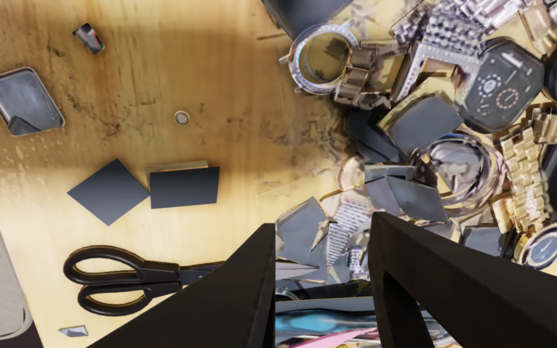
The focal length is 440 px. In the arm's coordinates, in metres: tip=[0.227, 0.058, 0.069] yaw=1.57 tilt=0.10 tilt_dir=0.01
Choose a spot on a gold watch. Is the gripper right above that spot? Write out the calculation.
Gold watch: at (513, 210)
Where the gripper would land: (297, 53)
Gap right in the picture ≈ 0.142 m
Gap up in the picture ≈ -0.101 m
Picture right, in the arm's axes = (cos(yaw), sin(yaw)) = (cos(1.57), sin(1.57)) = (0.001, 1.000)
Picture up, in the arm's axes = (-sin(yaw), cos(yaw)) = (-1.000, 0.001)
Move = gap right · picture right + gap up · picture up = 0.142 · (0.001, 1.000) + (-0.101) · (-1.000, 0.001) = (0.101, 0.142) m
Target = tip + move = (0.227, 0.058) + (0.101, 0.142) = (0.328, 0.200) m
Length of the move = √(0.101² + 0.142²) = 0.174 m
Lined up (within 0.02 m)? 0.174 ≥ 0.02, so no
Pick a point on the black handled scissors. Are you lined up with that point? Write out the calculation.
Black handled scissors: at (163, 277)
Where the gripper would land: (297, 53)
Gap right in the picture ≈ -0.092 m
Gap up in the picture ≈ -0.161 m
Picture right, in the arm's axes = (cos(yaw), sin(yaw)) = (cos(1.57), sin(1.57)) = (0.001, 1.000)
Picture up, in the arm's axes = (-sin(yaw), cos(yaw)) = (-1.000, 0.001)
Move = gap right · picture right + gap up · picture up = -0.092 · (0.001, 1.000) + (-0.161) · (-1.000, 0.001) = (0.161, -0.092) m
Target = tip + move = (0.227, 0.058) + (0.161, -0.092) = (0.388, -0.034) m
Length of the move = √(0.161² + (-0.092)²) = 0.185 m
Lined up (within 0.02 m)? 0.185 ≥ 0.02, so no
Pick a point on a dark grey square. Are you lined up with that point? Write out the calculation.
Dark grey square: at (102, 190)
Where the gripper would land: (297, 53)
Gap right in the picture ≈ -0.122 m
Gap up in the picture ≈ -0.089 m
Picture right, in the arm's axes = (cos(yaw), sin(yaw)) = (cos(1.57), sin(1.57)) = (0.001, 1.000)
Picture up, in the arm's axes = (-sin(yaw), cos(yaw)) = (-1.000, 0.001)
Move = gap right · picture right + gap up · picture up = -0.122 · (0.001, 1.000) + (-0.089) · (-1.000, 0.001) = (0.089, -0.122) m
Target = tip + move = (0.227, 0.058) + (0.089, -0.122) = (0.316, -0.064) m
Length of the move = √(0.089² + (-0.122)²) = 0.151 m
Lined up (within 0.02 m)? 0.151 ≥ 0.02, so no
